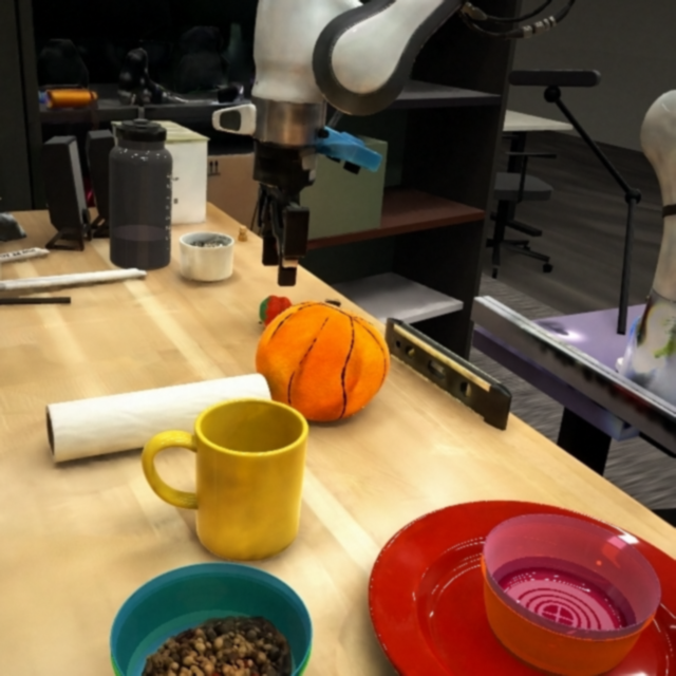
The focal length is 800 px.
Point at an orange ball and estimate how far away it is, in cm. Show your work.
Location: (333, 350)
Endpoints: (265, 329), (378, 391)
Apparent span = sqrt((378 - 265)^2 + (391 - 329)^2) = 129 px
True span ≈ 13.3 cm
Depth = focal length * true span / apparent span = 800 * 13.3 / 129 = 82.5 cm
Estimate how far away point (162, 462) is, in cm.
73.6
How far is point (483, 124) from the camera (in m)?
2.65
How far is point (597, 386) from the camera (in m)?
1.06
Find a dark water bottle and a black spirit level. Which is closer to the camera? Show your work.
Dark water bottle: at (147, 182), depth ≈ 114.6 cm
Black spirit level: at (419, 357), depth ≈ 93.9 cm
Comparison: 93.9 < 114.6
Closer: black spirit level
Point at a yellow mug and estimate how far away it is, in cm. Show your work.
Location: (249, 444)
Endpoints: (142, 468), (303, 485)
Apparent span = sqrt((303 - 142)^2 + (485 - 468)^2) = 162 px
True span ≈ 12.1 cm
Depth = focal length * true span / apparent span = 800 * 12.1 / 162 = 59.8 cm
